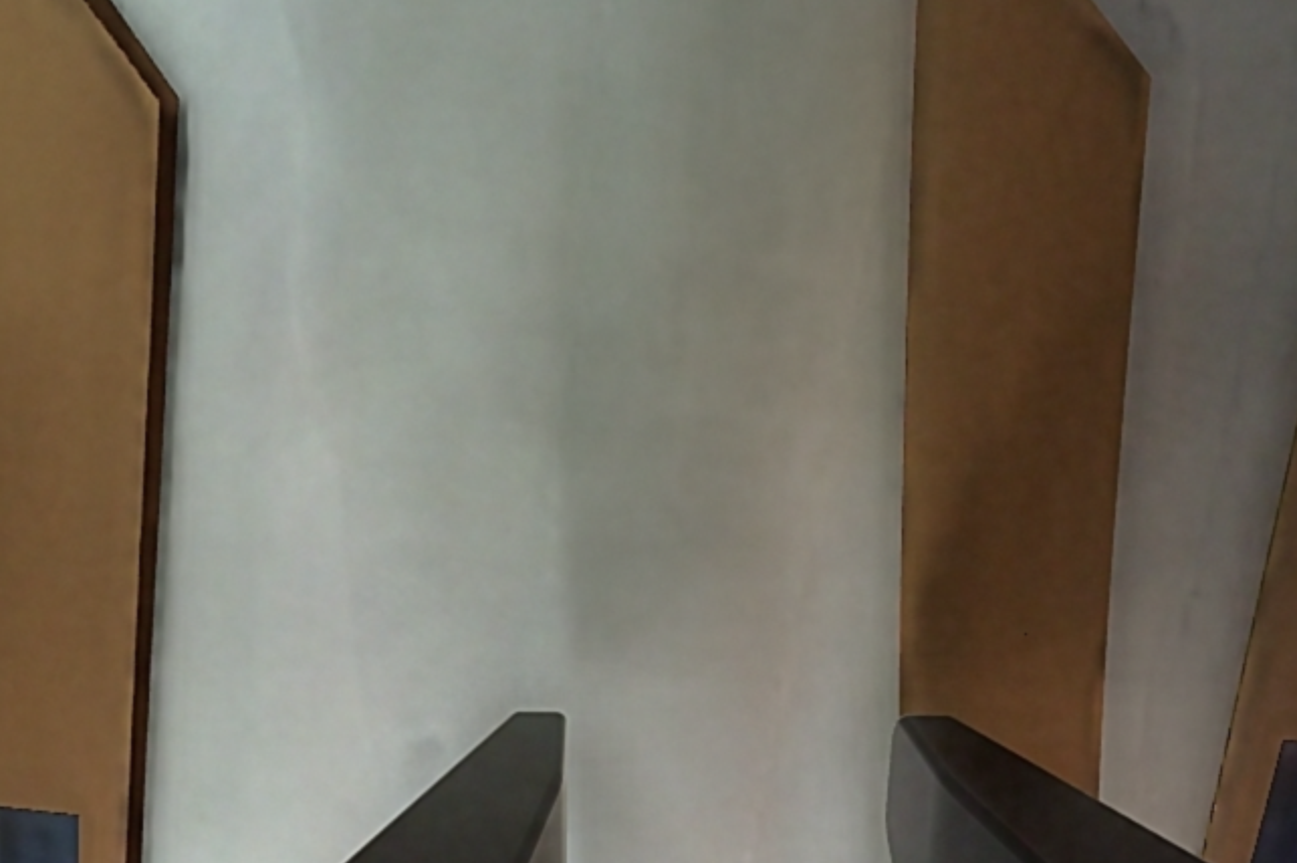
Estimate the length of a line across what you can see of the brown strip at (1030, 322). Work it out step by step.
Real span ≈ 1.7 cm
Endpoints: (907, 318), (1129, 327)
Apparent span = sqrt((1129 - 907)^2 + (327 - 318)^2) = 222 px
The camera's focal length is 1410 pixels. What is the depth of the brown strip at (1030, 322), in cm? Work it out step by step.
Depth = focal length * real span / apparent span = 1410 * 1.7 / 222 = 10.8 cm
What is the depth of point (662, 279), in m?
0.11
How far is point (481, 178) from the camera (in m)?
0.11
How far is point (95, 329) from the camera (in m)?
0.11
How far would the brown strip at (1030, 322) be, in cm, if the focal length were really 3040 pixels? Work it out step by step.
Depth = focal length * real span / apparent span = 3040 * 1.7 / 222 = 23.3 cm
